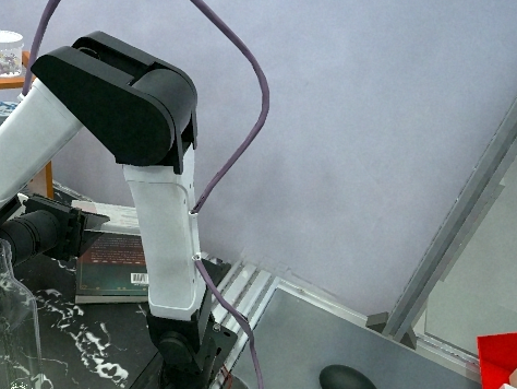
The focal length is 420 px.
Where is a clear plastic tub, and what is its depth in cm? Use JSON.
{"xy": [12, 62], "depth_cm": 63.3}
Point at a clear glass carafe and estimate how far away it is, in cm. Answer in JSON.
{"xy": [3, 372], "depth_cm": 42.9}
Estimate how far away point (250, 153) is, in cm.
68.8
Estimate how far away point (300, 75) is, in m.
0.59
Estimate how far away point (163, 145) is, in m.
0.34
